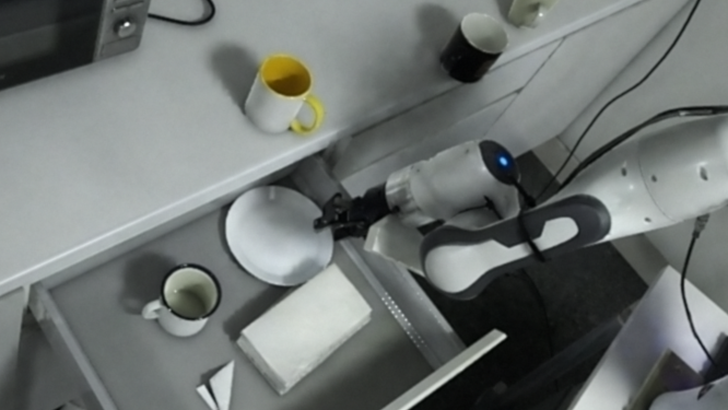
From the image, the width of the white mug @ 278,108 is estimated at 0.1 meters.
